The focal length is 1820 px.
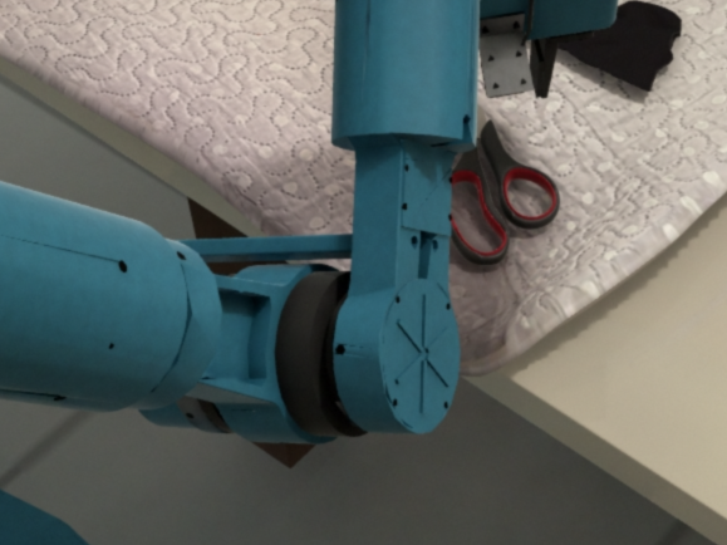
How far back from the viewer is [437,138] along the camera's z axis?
2.711ft

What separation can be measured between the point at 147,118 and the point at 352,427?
417mm

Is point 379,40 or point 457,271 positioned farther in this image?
point 457,271

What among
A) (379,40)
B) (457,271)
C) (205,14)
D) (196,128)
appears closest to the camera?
(379,40)

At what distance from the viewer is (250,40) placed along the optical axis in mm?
1239

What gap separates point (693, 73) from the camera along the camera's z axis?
3.895ft

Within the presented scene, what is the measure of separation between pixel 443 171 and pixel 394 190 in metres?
0.039

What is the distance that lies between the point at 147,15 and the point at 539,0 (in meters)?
0.354

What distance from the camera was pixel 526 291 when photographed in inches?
42.85

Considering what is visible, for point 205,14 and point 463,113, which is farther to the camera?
point 205,14

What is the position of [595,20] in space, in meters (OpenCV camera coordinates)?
(0.134, -0.145, 1.046)

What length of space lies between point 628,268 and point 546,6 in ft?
0.532

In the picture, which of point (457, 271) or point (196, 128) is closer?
point (457, 271)

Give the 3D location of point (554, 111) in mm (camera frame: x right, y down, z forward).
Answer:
(124, -105, 1181)

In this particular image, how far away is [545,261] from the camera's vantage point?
1106mm

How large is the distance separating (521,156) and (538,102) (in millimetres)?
43

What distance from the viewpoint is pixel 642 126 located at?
3.824 feet

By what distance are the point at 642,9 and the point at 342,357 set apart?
0.502 meters

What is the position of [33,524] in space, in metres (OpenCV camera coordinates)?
(-0.284, 0.217, 1.582)

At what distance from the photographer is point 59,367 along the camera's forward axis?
0.692m

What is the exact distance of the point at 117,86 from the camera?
122.7 cm

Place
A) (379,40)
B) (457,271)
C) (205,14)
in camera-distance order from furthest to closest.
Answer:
1. (205,14)
2. (457,271)
3. (379,40)

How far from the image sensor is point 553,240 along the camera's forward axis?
44.06 inches
